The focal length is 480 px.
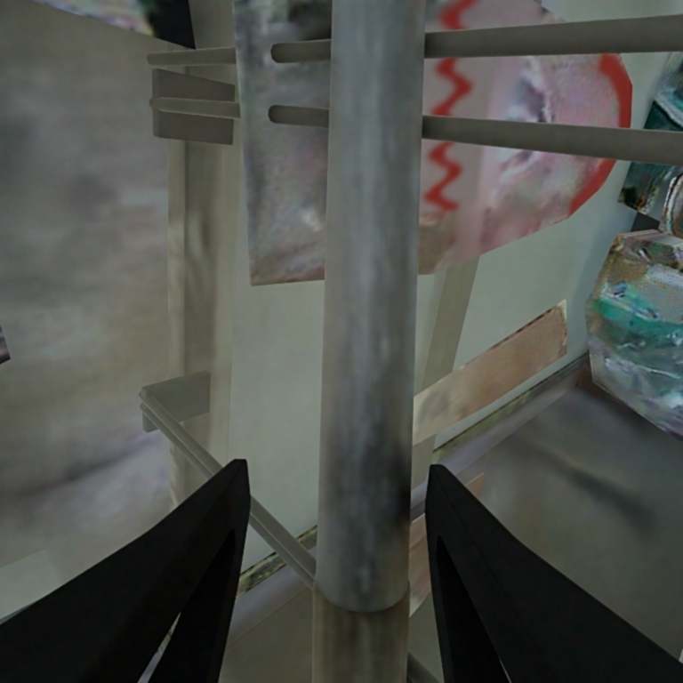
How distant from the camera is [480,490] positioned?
21.2 cm

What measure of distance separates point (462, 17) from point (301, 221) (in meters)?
0.092

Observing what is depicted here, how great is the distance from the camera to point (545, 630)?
0.054m

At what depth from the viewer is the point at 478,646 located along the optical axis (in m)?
0.086

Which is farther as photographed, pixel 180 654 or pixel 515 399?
pixel 515 399

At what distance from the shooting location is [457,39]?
0.299ft

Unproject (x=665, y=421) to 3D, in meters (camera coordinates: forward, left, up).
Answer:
(0.703, -0.473, -0.117)

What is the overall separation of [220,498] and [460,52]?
0.310 feet

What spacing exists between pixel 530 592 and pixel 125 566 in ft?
0.172

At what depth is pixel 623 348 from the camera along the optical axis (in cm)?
71.5

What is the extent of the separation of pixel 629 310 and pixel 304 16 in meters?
0.715

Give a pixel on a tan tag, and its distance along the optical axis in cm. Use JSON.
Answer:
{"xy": [443, 407], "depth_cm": 21.4}

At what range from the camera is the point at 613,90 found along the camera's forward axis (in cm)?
23.7

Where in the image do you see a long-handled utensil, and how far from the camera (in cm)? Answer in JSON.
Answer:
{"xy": [357, 187], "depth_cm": 9.0}

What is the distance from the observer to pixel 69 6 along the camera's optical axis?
0.365 feet

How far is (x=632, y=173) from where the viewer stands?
2.436 ft

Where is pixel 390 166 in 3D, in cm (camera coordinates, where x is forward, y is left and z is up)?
(8.9, -0.9, 3.2)

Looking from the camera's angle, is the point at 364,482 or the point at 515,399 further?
the point at 515,399

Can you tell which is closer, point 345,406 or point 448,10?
point 345,406
